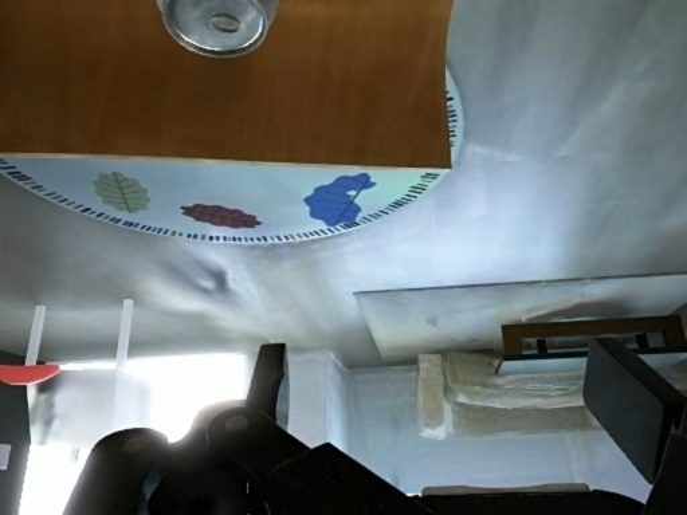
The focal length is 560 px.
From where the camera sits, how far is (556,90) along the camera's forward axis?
1.47 meters

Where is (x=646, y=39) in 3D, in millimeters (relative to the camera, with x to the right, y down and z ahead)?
(700, -505, 1300)

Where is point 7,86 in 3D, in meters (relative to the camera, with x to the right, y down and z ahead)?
(-0.246, -0.125, 0.411)

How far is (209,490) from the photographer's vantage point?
10.7cm

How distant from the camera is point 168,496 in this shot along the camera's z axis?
10.4 centimetres

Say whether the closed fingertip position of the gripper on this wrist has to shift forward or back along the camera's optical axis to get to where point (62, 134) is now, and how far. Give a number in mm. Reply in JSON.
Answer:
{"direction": "forward", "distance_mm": 233}

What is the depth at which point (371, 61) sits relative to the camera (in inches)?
17.50

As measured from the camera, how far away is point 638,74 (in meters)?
1.41

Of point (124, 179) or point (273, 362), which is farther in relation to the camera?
point (124, 179)

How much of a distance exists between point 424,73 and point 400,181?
145.5cm

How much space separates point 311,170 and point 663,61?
1010mm

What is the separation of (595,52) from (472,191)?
0.71 m

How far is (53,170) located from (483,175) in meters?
1.40

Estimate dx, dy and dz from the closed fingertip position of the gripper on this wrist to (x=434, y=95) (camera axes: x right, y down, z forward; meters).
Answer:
(0.046, -0.159, 0.276)

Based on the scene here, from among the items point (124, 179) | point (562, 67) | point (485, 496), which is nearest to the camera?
point (485, 496)

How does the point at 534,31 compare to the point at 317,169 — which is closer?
the point at 534,31

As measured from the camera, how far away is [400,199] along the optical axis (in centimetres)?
201.7

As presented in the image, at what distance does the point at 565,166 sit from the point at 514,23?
28.42 inches

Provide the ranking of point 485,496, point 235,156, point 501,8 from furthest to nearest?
1. point 501,8
2. point 235,156
3. point 485,496

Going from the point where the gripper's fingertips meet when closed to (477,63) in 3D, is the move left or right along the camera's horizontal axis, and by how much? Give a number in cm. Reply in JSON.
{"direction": "right", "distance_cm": 29.9}

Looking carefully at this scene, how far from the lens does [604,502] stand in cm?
9.4

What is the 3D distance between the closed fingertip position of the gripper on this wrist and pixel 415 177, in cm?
173.8

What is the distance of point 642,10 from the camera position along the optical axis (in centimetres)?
121.6

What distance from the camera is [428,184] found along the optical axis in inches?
75.48

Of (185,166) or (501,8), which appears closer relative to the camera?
(501,8)

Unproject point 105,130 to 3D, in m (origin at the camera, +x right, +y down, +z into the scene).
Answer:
(-0.174, -0.093, 0.410)

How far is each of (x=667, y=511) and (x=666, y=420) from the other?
0.05 m
